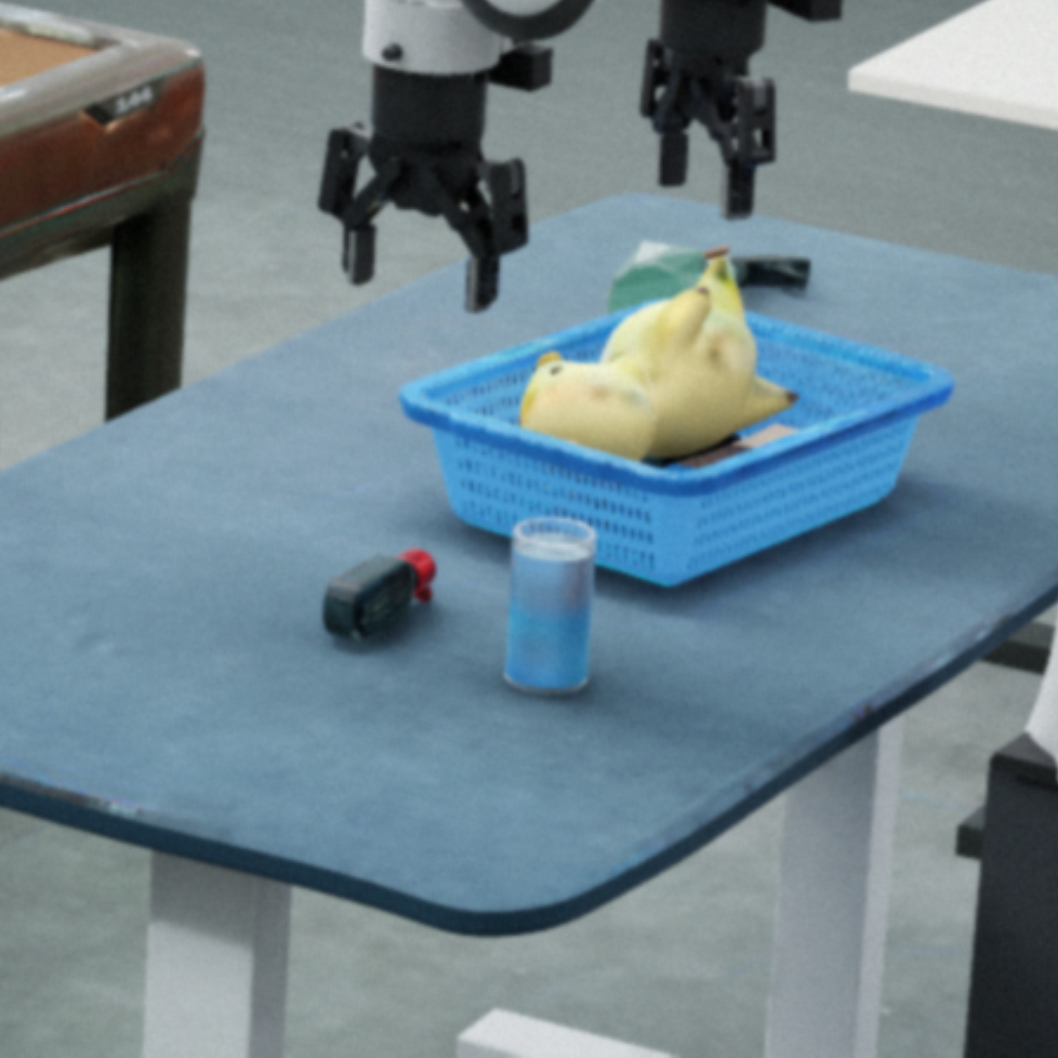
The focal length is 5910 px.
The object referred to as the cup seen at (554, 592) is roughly 12 centimetres long.
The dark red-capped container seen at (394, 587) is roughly 5 centimetres across.
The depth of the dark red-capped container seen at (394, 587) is 394 centimetres.
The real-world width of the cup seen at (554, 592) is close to 5 centimetres.
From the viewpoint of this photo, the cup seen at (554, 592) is 383 centimetres away.
